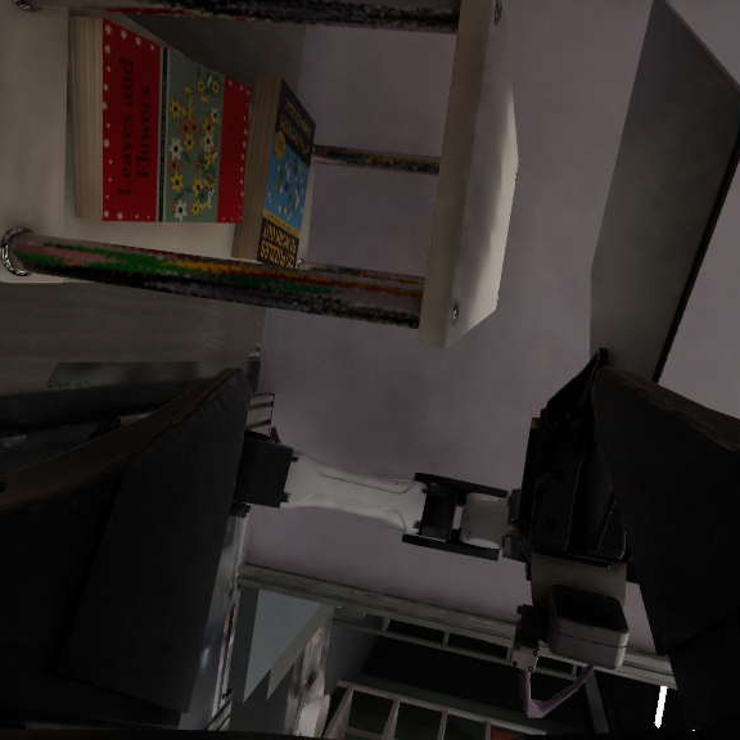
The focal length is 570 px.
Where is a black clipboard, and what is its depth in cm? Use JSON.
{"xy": [650, 267], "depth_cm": 25.1}
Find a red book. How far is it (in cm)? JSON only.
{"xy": [184, 138], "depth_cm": 47.8}
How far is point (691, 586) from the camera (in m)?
0.102
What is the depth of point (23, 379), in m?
0.479
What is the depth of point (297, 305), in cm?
33.1
